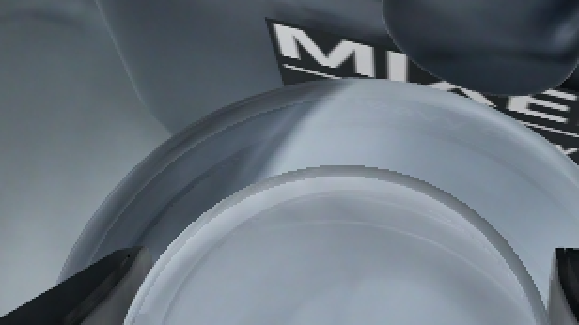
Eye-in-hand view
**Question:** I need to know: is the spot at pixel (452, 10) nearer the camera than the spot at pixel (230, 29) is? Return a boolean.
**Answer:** true

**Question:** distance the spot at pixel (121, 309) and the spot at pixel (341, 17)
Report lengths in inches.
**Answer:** 3.6 inches

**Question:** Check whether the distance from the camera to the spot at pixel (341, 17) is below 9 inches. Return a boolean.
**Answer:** true

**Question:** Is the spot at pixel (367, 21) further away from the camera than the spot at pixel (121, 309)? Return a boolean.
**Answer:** true

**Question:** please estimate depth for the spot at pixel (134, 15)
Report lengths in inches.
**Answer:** 7.8 inches

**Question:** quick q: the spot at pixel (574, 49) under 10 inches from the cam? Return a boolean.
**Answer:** true

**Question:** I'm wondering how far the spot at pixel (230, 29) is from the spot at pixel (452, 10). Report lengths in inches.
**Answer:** 2.6 inches

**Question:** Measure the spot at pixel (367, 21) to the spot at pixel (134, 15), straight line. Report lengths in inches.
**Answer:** 2.1 inches

